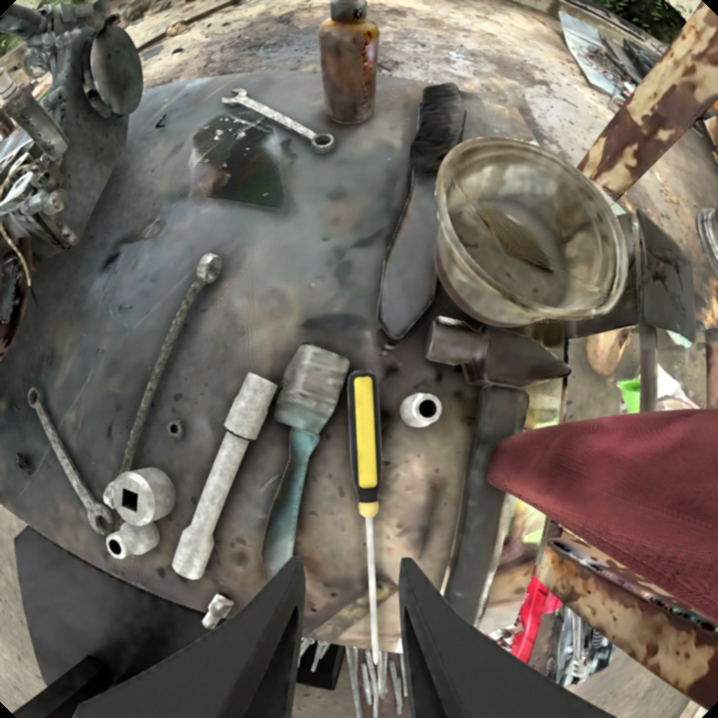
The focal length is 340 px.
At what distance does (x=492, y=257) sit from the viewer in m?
0.197

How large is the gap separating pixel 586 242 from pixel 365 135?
8.24 inches

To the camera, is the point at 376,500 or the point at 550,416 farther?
the point at 550,416

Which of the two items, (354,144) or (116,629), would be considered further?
(116,629)

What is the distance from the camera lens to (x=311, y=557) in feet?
0.657

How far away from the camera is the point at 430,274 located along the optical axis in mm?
224

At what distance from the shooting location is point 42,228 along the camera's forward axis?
166 millimetres

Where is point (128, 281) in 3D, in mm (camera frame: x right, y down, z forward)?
(-190, -64, 233)

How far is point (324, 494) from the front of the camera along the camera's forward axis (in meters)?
0.209

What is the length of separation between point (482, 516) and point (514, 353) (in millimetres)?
107

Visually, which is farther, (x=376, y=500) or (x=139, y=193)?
(x=139, y=193)

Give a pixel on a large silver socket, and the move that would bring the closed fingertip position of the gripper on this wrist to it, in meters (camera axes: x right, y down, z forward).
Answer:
[157,494], offset (-0.127, 0.023, 0.092)

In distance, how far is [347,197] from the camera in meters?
0.249

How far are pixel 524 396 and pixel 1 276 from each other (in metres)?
0.395

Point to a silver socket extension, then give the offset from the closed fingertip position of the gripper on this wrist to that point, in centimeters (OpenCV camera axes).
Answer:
(195, 554), offset (-10.2, 6.2, 8.9)

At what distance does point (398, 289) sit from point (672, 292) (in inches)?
10.02

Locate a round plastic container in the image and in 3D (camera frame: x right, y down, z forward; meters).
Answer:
(510, 234), at (0.098, -0.081, 0.198)

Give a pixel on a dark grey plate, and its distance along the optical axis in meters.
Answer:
[667, 272], 0.208 meters

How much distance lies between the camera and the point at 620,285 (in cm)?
14.0

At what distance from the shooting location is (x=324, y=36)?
0.566 feet

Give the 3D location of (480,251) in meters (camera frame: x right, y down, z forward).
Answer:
(0.076, -0.067, 0.198)

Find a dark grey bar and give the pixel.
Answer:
(472, 563)
